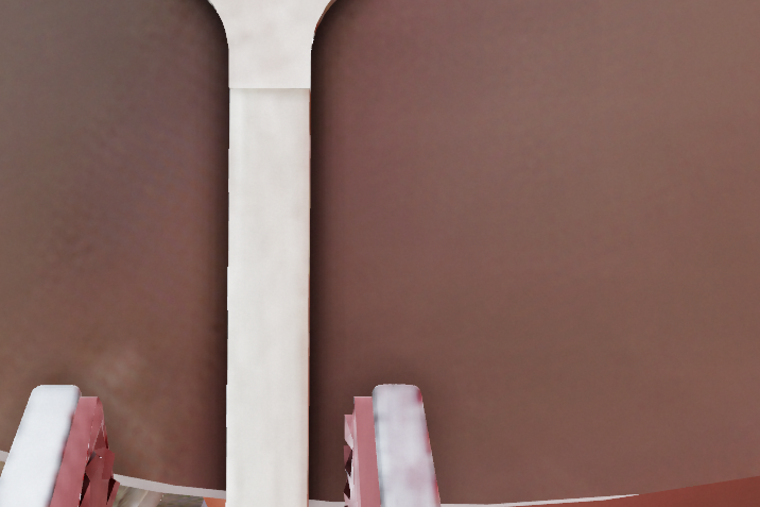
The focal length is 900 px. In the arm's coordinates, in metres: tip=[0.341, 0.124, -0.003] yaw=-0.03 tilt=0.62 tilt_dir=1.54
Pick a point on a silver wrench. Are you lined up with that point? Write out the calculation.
Silver wrench: pixel (259, 487)
Where the gripper would land, going straight down: (245, 387)
Offset right in the image ~ 0.002 m
Offset up in the image ~ -0.015 m
Image right, in the arm's axes = (cos(yaw), sin(yaw)) = (cos(-0.03), sin(-0.03)) = (1.000, -0.030)
Image up, in the arm's axes = (-sin(yaw), cos(yaw)) = (0.030, 1.000)
Move = offset right * image right + offset up * image up = 0.002 * (1.000, -0.030) + (-0.015) * (0.030, 1.000) = (0.002, -0.015) m
Goal = tip + move = (0.341, 0.124) + (0.002, -0.015) = (0.343, 0.109) m
Distance to move = sqrt(0.002**2 + (-0.015)**2) = 0.015 m
Lined up (within 0.02 m)? 0.015 < 0.02, so yes
